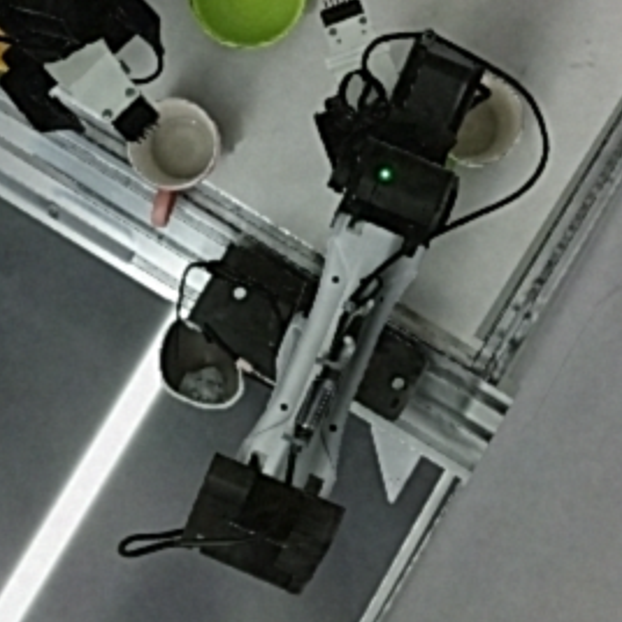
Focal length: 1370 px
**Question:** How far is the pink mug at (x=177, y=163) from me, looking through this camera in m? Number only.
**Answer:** 1.31

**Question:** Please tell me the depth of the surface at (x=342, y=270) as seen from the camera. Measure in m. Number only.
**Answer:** 0.92

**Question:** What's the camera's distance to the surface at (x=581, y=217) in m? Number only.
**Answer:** 1.35

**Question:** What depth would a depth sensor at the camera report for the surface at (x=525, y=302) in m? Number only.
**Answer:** 1.36

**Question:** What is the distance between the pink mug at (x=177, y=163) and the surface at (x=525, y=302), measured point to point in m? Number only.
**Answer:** 0.37

